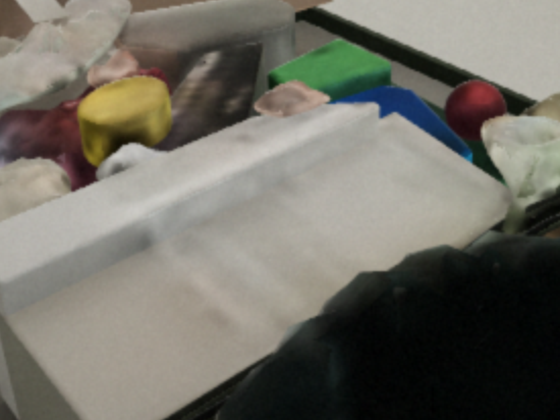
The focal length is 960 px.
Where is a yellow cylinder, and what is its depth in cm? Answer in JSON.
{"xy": [127, 105], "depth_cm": 40.2}
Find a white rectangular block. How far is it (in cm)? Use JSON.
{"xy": [15, 274], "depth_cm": 29.7}
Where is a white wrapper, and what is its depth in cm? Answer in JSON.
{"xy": [27, 74], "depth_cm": 42.2}
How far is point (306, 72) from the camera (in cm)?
44.4
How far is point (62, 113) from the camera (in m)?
0.43
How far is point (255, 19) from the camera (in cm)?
49.7
